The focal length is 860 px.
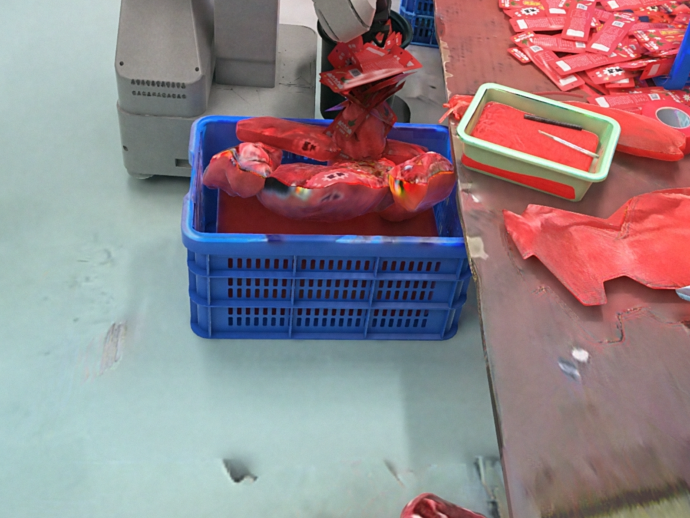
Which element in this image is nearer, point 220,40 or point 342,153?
point 342,153

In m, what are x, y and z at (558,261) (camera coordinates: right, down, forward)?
(0.405, 0.006, 1.632)

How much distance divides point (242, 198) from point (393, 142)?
385 millimetres

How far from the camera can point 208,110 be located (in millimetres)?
2187

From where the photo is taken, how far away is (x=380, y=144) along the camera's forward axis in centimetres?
197.3

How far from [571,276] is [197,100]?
3.393 feet

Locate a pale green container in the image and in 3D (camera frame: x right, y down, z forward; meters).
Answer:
(478, 149), at (0.279, -0.230, 1.810)

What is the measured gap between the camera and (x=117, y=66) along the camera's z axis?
81.98 inches

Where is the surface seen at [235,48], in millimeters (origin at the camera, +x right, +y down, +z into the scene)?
(-276, -534, 2190)

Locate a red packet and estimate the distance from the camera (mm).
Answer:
[589,59], 2164 mm

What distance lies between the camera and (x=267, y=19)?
2.134 meters

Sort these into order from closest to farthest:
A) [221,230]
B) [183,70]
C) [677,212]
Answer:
[677,212] < [221,230] < [183,70]

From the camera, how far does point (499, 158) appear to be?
5.921ft

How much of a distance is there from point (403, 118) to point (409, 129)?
1.201ft

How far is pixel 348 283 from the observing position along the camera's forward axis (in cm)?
195.5

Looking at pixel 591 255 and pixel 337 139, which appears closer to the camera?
pixel 591 255

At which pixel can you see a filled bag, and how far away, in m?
(343, 185), 1.784 m

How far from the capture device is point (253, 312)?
1958 millimetres

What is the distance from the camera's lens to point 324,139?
6.524ft

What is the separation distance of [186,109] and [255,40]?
24.9cm
